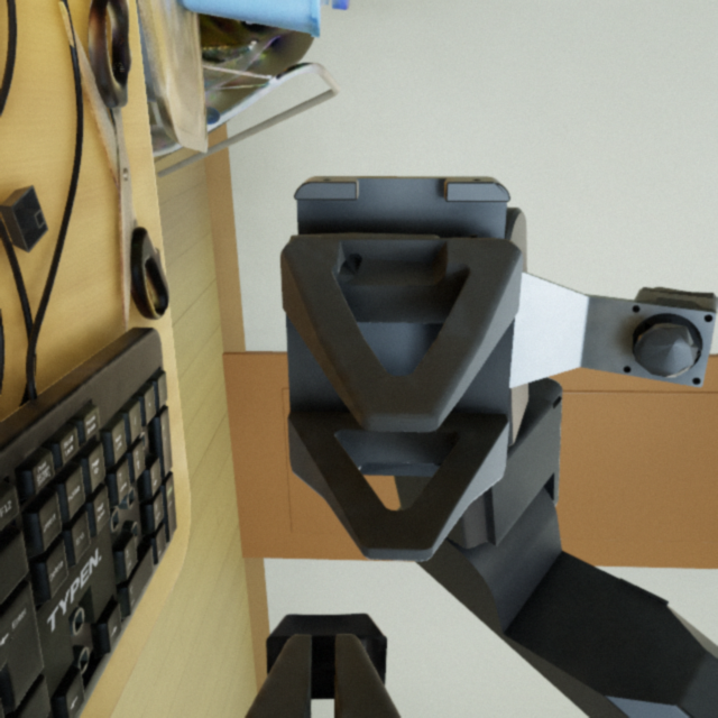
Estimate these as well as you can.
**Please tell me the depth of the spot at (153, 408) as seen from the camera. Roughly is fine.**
0.33 meters

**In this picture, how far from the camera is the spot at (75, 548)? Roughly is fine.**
0.25 meters

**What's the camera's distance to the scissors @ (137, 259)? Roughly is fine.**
0.34 meters

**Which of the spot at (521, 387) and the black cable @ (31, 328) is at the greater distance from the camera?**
the spot at (521, 387)

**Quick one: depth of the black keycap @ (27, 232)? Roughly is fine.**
0.25 meters

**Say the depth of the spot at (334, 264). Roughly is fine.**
0.18 meters

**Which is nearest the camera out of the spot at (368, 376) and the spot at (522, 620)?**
the spot at (368, 376)

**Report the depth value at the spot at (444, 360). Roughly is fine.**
0.15 meters

